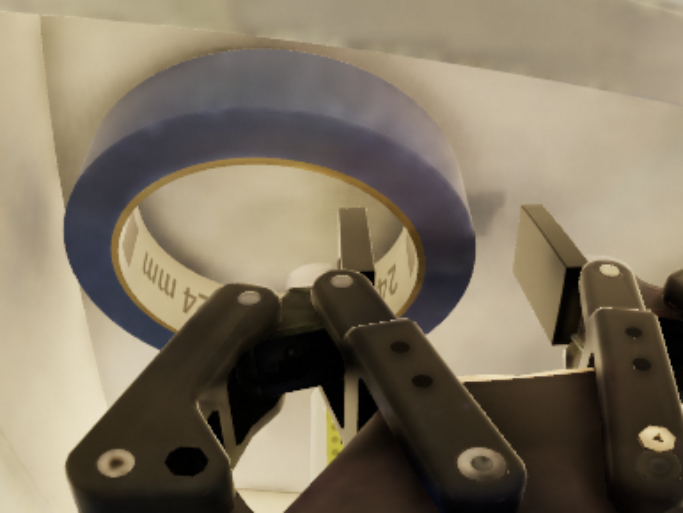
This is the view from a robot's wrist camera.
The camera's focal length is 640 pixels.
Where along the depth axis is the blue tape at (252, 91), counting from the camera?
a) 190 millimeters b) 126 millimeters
b) 126 millimeters
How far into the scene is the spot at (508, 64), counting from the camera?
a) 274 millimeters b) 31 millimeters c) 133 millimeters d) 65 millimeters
d) 65 millimeters
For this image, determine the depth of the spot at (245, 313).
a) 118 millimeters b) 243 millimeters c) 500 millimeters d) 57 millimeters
a) 118 millimeters
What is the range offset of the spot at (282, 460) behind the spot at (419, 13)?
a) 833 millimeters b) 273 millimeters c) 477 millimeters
b) 273 millimeters
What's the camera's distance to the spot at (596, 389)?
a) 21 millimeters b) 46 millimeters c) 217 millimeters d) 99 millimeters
d) 99 millimeters
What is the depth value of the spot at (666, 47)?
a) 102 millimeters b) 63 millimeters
b) 63 millimeters
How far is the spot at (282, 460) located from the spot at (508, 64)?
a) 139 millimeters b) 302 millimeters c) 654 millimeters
b) 302 millimeters
